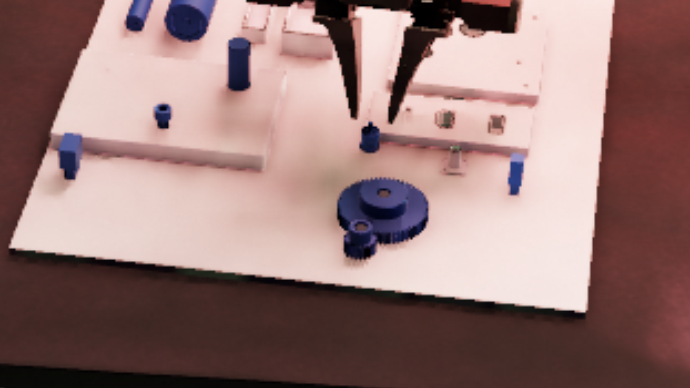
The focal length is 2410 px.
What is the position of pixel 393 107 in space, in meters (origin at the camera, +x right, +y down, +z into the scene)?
(0.034, -0.060, 1.670)

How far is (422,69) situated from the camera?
1.76 metres

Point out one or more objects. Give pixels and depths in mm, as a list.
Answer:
- large blue cylinder (191, 23): 1787 mm

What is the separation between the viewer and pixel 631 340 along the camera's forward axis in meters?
1.55

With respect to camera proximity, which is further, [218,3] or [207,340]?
[218,3]

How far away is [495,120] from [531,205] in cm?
9.3

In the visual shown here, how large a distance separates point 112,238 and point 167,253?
0.133 ft

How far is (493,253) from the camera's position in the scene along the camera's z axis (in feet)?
5.29

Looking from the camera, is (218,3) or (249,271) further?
(218,3)

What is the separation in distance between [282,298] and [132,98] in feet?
0.73

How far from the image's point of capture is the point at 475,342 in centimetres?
154.9

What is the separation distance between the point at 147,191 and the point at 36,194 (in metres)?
0.07

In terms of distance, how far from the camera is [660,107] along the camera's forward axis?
1762 millimetres

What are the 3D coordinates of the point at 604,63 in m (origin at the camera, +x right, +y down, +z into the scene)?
(0.193, -0.097, 1.793)

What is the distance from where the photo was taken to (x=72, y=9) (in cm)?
183.7

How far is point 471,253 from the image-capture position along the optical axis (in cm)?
161.0

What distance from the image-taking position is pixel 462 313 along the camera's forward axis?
157.1cm

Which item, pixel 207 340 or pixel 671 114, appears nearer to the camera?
pixel 207 340
